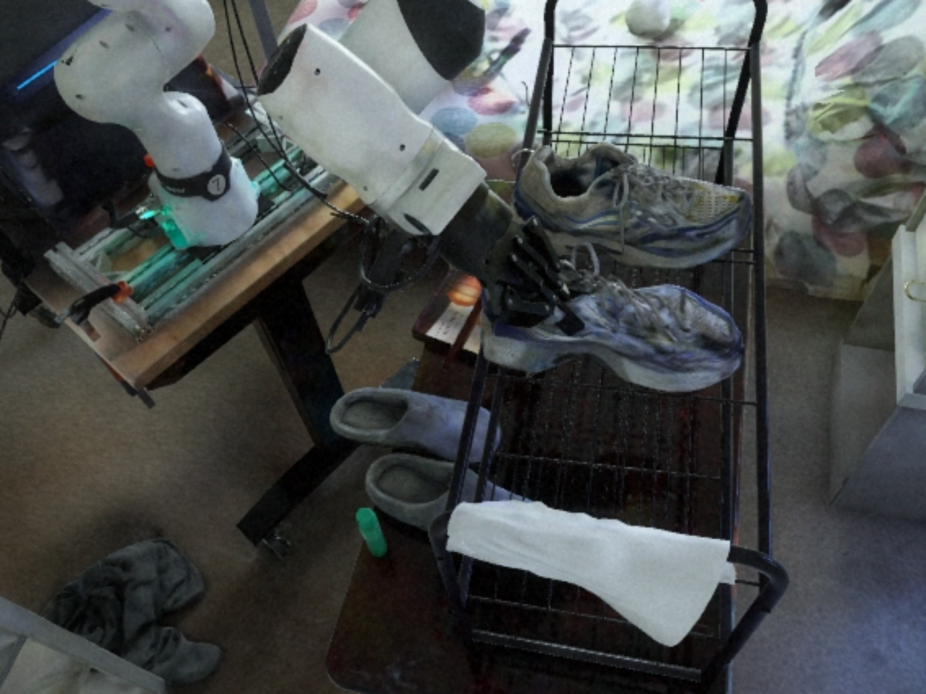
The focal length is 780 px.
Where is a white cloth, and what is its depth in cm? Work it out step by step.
Position in the image: (644, 580)
Opposite edges: (447, 541), (711, 596)
Span in pixels = √((711 − 447)² + (596 − 541)²) = 270 px
Real span ≈ 21.6 cm
Depth = focal length × real span ÷ span in pixels = 780 × 21.6 ÷ 270 = 62.4 cm
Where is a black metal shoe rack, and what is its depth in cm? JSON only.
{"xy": [776, 585], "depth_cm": 62.1}
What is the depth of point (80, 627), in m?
1.84
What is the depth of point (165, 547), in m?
1.92
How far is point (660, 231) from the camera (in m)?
0.86
